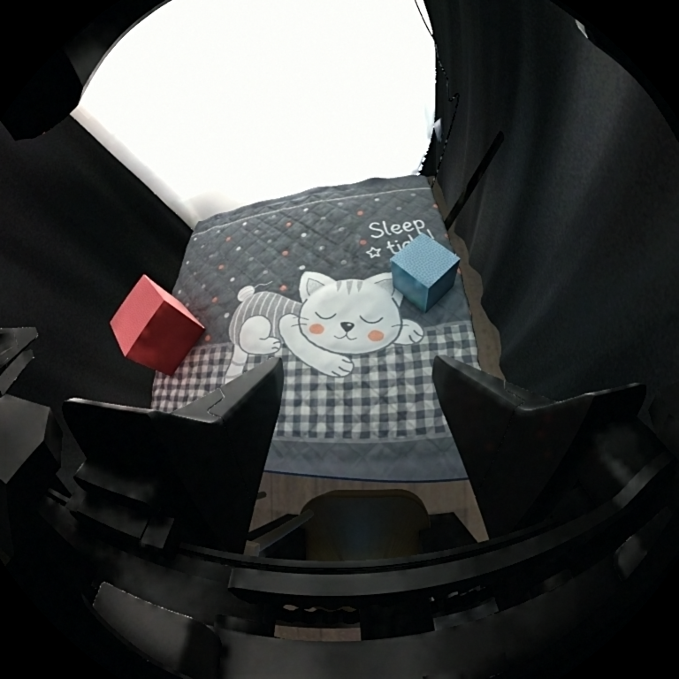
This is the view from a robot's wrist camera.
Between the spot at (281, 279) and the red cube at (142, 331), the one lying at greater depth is the spot at (281, 279).
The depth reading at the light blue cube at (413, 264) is 30.2 centimeters.
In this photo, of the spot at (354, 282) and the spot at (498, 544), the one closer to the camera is the spot at (498, 544).
